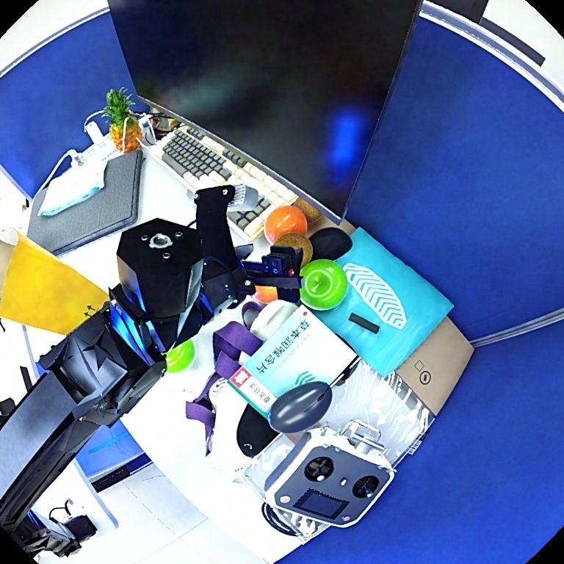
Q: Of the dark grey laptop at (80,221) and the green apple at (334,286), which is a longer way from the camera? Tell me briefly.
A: The dark grey laptop, by depth.
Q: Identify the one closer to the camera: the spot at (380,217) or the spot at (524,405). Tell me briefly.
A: The nearer one is the spot at (524,405).
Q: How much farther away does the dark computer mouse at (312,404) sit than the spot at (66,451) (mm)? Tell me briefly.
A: Around 175 mm, I think.
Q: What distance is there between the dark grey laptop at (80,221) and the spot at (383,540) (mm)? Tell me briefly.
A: Close to 861 mm.
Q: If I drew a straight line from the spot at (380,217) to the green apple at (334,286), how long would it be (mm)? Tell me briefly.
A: They're about 174 mm apart.
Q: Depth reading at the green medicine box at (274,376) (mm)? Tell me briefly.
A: Its depth is about 321 mm.
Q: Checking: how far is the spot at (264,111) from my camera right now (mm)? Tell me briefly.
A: The spot at (264,111) sits about 264 mm away.
